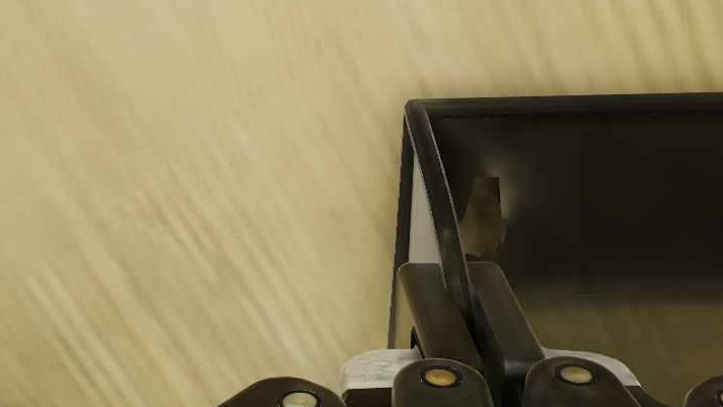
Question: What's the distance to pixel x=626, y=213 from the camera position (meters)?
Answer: Around 0.20 m.

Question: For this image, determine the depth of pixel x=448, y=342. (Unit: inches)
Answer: Around 6 in.

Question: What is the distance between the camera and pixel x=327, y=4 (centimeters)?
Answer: Around 20 cm.

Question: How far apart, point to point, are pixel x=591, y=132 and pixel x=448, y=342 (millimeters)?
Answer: Around 74 mm.

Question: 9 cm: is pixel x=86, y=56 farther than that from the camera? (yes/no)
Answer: Yes.

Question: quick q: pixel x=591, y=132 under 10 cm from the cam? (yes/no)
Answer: No.

